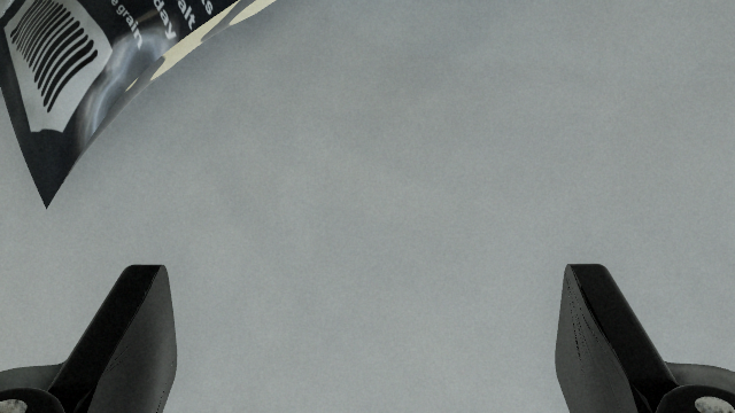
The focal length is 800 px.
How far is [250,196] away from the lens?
207 millimetres

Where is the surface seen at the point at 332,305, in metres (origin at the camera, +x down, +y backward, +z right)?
(0.026, -0.206, -0.009)

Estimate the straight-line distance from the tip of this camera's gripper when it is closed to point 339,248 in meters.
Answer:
0.061

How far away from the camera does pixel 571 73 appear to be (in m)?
0.196

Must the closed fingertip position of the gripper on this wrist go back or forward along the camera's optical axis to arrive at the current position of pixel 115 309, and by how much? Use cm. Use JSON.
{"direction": "back", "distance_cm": 2.7}

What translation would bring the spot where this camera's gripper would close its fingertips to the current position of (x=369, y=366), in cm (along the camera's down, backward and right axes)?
(2.5, -6.1, 0.1)

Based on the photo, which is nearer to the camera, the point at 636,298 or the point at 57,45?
the point at 57,45

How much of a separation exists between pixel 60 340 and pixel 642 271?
0.502 ft

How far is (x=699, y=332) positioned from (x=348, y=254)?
89 millimetres

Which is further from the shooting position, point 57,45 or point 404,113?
point 404,113

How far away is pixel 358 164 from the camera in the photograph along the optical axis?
20.3 centimetres

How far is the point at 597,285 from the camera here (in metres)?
0.124

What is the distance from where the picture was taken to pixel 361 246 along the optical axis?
0.670 ft

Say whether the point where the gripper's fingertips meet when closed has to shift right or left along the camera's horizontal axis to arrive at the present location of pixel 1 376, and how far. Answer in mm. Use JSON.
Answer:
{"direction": "left", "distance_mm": 49}

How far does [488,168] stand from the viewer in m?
0.200

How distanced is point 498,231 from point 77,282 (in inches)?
4.43

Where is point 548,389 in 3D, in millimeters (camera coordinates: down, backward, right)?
(46, -200, 46)

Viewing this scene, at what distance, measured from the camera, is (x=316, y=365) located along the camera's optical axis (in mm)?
207

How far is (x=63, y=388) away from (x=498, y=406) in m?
0.128

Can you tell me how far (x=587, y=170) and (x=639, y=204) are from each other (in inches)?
0.59

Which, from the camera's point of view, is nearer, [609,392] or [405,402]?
[609,392]

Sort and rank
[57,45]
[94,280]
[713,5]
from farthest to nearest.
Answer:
[94,280], [713,5], [57,45]

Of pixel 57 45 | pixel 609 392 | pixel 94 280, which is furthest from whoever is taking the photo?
pixel 94 280

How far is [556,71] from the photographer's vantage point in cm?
19.7

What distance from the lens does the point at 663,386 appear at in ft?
0.329

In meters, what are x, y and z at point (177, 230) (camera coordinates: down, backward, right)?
(0.006, -0.210, -0.050)

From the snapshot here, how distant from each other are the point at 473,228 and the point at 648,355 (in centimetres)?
9.6
